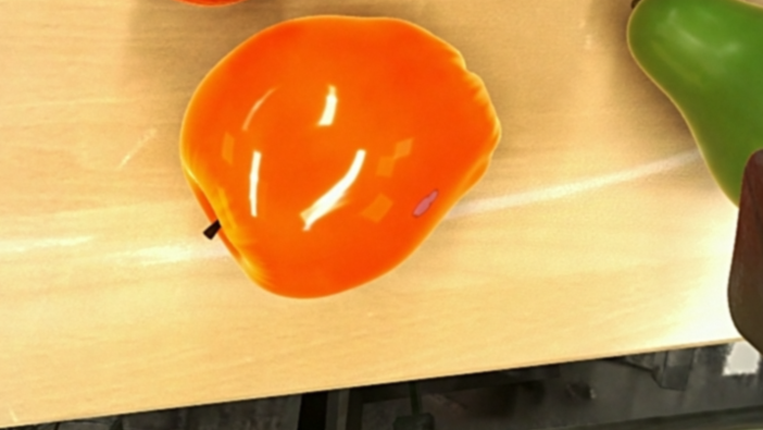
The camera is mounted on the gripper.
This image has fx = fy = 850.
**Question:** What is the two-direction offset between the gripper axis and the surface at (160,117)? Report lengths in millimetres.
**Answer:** left 65 mm, down 43 mm

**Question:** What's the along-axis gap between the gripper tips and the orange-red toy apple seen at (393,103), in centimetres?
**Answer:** 10.5 cm

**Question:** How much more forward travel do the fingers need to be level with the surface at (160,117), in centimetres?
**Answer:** 17.1 cm

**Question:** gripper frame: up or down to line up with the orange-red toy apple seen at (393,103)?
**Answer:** down

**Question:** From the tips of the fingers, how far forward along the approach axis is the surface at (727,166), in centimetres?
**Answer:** 12.6 cm

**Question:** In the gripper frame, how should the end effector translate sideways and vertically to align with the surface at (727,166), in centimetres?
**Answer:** right 10.6 cm, down 4.4 cm

